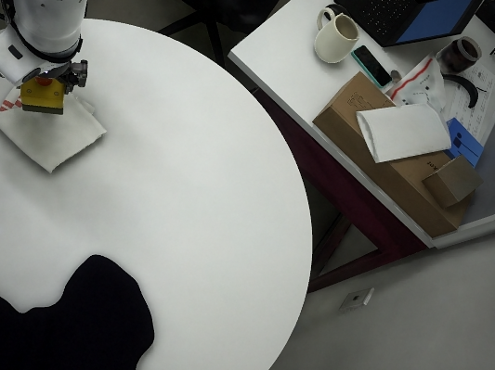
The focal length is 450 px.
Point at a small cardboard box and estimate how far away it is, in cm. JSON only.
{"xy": [456, 171], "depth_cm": 113.5}
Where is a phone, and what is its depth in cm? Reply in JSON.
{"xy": [358, 54], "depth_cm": 136.6}
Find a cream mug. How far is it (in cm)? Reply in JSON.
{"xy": [344, 30], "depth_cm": 130.6}
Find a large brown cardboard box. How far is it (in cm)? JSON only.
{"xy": [399, 190], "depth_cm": 116.7}
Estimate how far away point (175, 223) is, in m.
0.952
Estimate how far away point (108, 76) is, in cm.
102.9
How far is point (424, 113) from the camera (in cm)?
123.3
